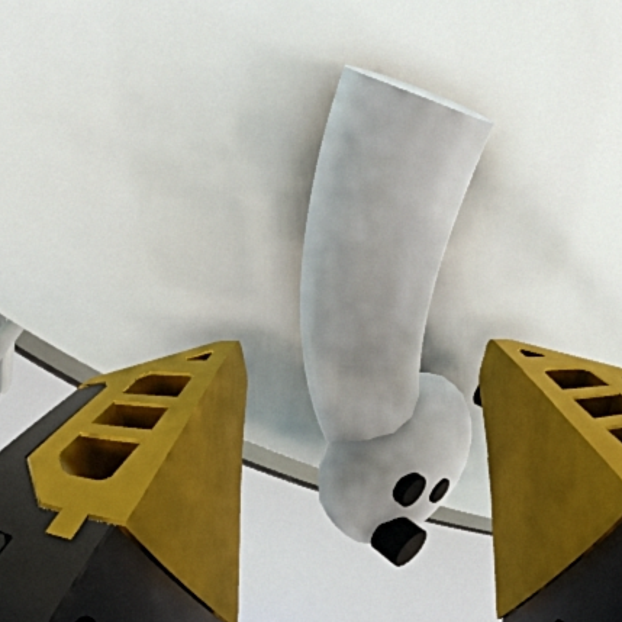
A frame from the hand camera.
Is the camera more than 4 centimeters away from the spot at (x=251, y=38)?
Options: No | Yes
-> Yes
Tell me how far into the scene the white curved cylinder at (x=374, y=283) sits, measured from the camera.
Options: 7 centimeters | 5 centimeters
-> 7 centimeters
Give me the difference in range between the spot at (x=168, y=319) and the spot at (x=364, y=199), the first being farther.
Options: 9 centimeters | 5 centimeters
-> 5 centimeters
Estimate, in the real 3D scene, the distance from the spot at (x=168, y=319) to the white curved cylinder at (x=374, y=283).
Options: 7 centimeters | 4 centimeters
-> 7 centimeters
Guess how far the spot at (x=103, y=71) is from the lens.
Options: 15 centimeters | 11 centimeters | 8 centimeters | 5 centimeters
-> 8 centimeters
For the spot at (x=264, y=348) and the spot at (x=573, y=16), how much farther from the camera is the first?
Options: 4 centimeters | 6 centimeters
-> 6 centimeters
I'd like the distance from the camera to the spot at (x=309, y=186).
Options: 16 centimeters | 9 centimeters
-> 9 centimeters
What's the distance between the spot at (x=103, y=71) and the spot at (x=251, y=38)?
Options: 6 centimeters | 4 centimeters
-> 4 centimeters
